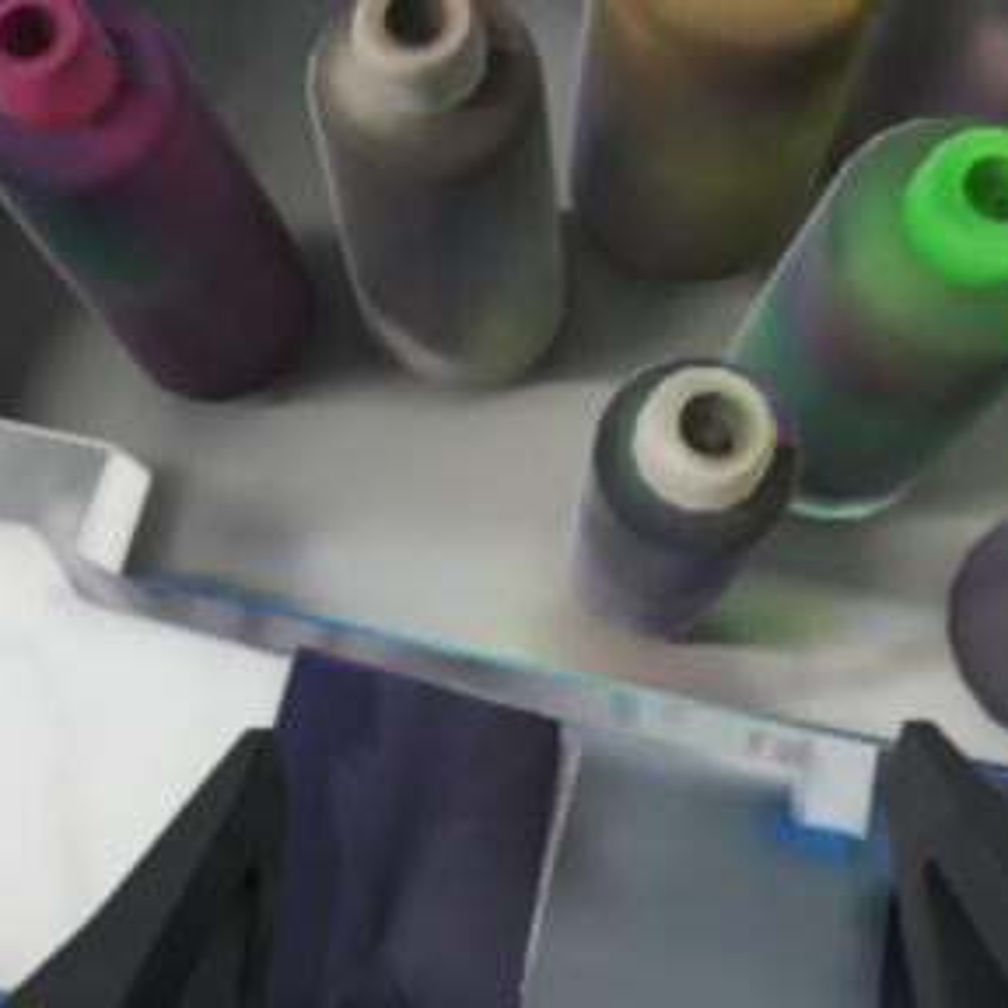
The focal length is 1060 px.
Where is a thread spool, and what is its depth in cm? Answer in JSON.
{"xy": [99, 96], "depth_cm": 20.6}
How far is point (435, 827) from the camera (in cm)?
20.3
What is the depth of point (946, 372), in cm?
21.0
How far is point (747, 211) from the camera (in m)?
0.287
